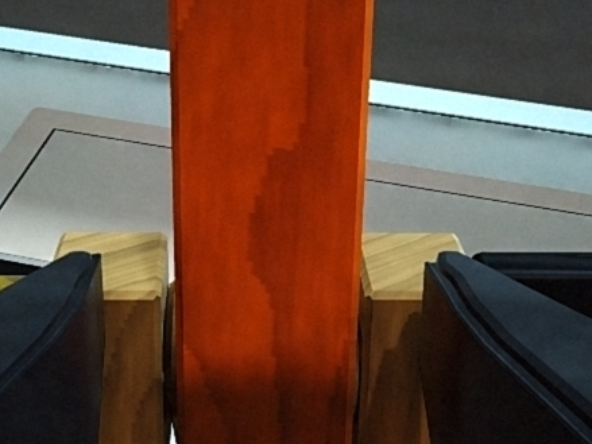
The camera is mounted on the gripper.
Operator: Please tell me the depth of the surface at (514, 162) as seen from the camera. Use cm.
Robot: approx. 45.6 cm
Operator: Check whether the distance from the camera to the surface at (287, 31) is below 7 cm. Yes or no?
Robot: no
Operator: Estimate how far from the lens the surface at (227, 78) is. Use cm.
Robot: approx. 9.2 cm
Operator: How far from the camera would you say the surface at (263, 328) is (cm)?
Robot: approx. 10.2 cm
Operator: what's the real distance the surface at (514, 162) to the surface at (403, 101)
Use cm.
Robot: approx. 5.7 cm
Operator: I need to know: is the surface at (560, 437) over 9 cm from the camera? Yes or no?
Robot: no
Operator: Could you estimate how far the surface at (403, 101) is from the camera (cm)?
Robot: approx. 48.6 cm
